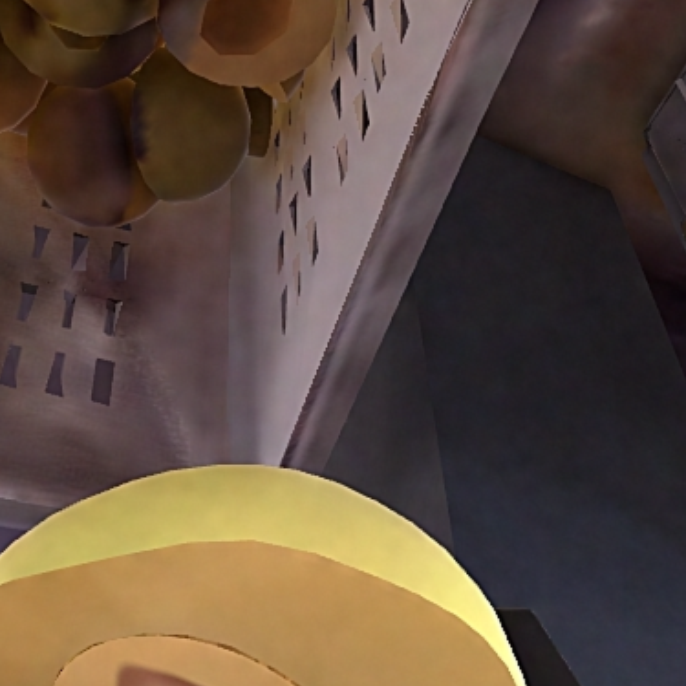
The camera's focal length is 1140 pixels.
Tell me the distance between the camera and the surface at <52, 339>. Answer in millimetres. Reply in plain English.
Around 444 mm.
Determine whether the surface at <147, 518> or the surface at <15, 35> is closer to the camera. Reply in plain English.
The surface at <147, 518>, it seems.
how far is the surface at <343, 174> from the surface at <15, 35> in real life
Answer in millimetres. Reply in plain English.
I'd say 145 mm.
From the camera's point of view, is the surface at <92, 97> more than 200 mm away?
yes
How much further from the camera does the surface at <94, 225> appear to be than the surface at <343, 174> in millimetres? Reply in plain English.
About 109 mm further away.
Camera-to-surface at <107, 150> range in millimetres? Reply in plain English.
Maybe 456 mm.
